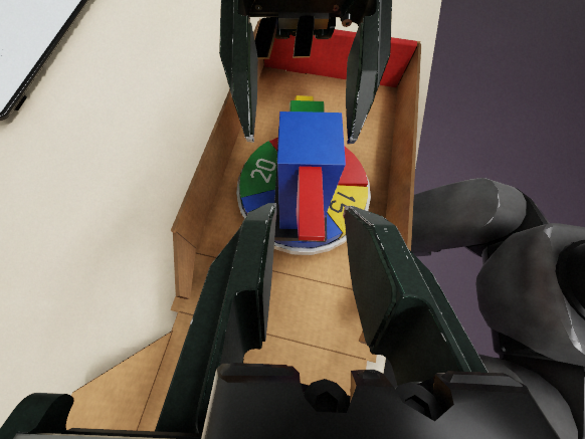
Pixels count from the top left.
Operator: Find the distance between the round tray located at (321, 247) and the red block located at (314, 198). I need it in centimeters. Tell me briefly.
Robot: It's about 10.2 cm.
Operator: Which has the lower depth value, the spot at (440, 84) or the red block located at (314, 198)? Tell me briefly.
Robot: The nearer one is the red block located at (314, 198).
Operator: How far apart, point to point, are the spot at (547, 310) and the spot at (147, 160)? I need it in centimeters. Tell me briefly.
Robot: They're about 39.9 cm apart.
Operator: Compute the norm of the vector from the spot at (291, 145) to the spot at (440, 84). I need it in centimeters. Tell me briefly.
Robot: Approximately 162.7 cm.
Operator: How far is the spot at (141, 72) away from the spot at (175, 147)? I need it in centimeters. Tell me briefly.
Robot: roughly 11.9 cm
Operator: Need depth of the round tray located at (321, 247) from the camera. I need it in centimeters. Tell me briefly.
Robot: The round tray located at (321, 247) sits about 20.1 cm away.
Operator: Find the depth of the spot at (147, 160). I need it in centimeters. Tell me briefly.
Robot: Somewhere near 24.2 cm.
